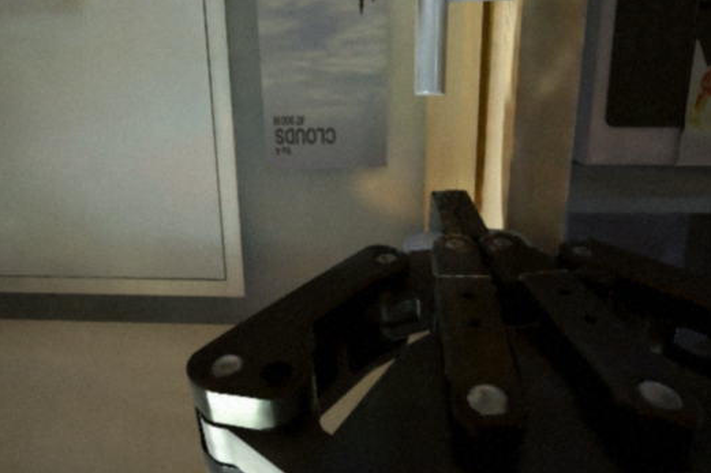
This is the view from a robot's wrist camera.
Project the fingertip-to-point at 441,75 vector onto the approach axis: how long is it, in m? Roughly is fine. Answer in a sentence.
Along where the gripper points, the separation between its tips and the point at 441,75 is 0.03 m.
